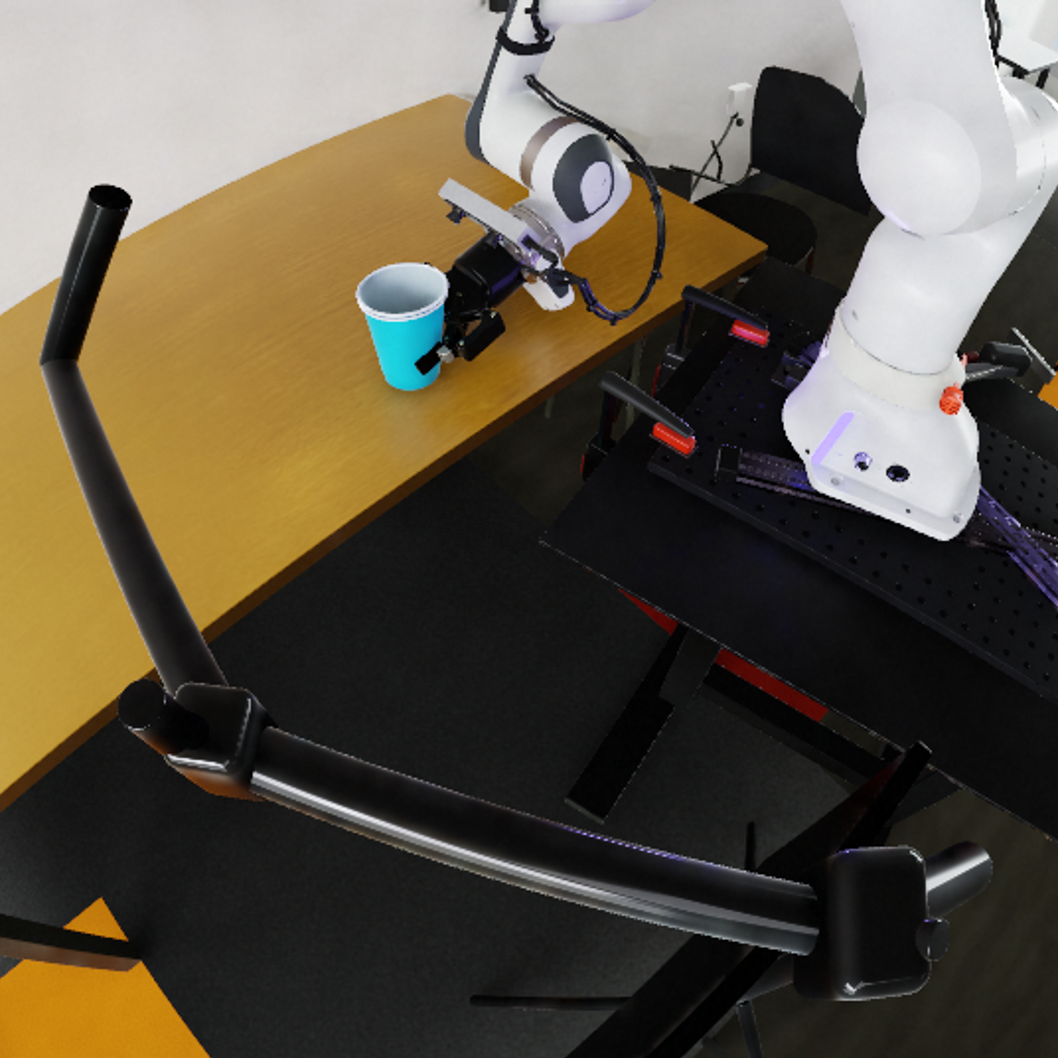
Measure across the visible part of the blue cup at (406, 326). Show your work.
Real span ≈ 7.7 cm
Edge pixels: (369, 326), (441, 326)
Apparent span = 441 − 369 = 72 px
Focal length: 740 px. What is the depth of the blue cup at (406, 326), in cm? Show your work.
Distance from the camera = focal length × real span ÷ apparent span = 740 × 7.7 ÷ 72 = 79.1 cm
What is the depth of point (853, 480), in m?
0.66
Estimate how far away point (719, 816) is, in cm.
129.2
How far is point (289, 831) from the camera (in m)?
1.25
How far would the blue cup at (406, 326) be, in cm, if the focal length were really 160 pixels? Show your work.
Distance from the camera = focal length × real span ÷ apparent span = 160 × 7.7 ÷ 72 = 17.1 cm
